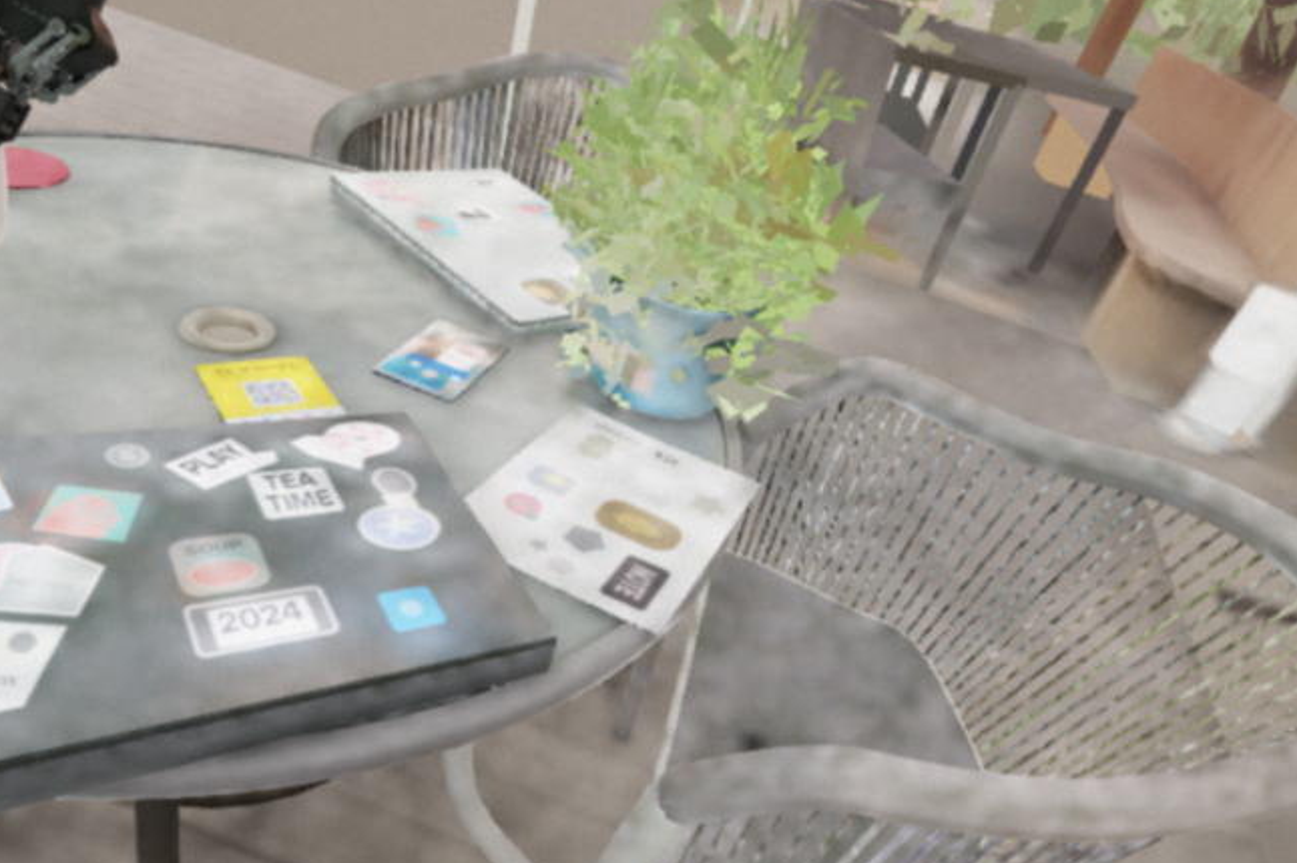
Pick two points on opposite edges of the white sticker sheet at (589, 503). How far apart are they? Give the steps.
Physical size ≈ 16.3 cm
Edge pixels: (506, 465), (710, 560)
Size in the image = √((710 − 506)² + (560 − 465)²) = 225 px
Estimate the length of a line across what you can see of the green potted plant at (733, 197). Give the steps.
Physical size ≈ 21.7 cm
Edge pixels: (552, 204), (839, 193)
Size in the image = √((839 − 552)² + (204 − 193)²) = 287 px
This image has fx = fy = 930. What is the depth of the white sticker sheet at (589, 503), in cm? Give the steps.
Depth = focal length × physical size / size in the image = 930 × 16.3 / 225 = 67.4 cm
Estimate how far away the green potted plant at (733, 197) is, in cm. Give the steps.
Depth = focal length × physical size / size in the image = 930 × 21.7 / 287 = 70.3 cm
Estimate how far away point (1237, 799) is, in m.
0.609
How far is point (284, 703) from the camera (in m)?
0.431
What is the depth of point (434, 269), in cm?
86.8
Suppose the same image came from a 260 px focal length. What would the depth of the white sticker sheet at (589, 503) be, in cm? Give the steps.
Depth = focal length × physical size / size in the image = 260 × 16.3 / 225 = 18.8 cm
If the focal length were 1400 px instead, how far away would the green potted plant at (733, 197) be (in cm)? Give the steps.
Depth = focal length × physical size / size in the image = 1400 × 21.7 / 287 = 105.9 cm
